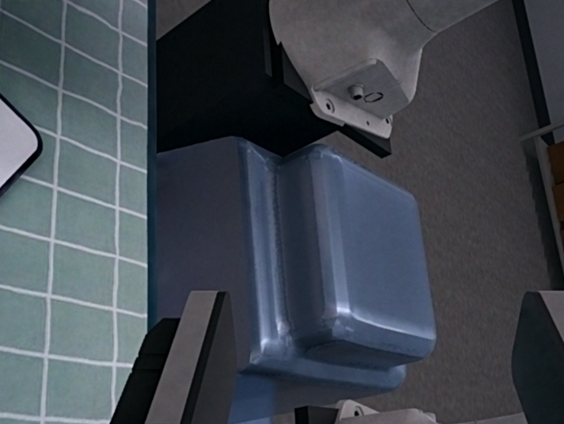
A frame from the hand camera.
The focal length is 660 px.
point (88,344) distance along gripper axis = 9.3 inches
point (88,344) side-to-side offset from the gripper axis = Left by 6.7 inches
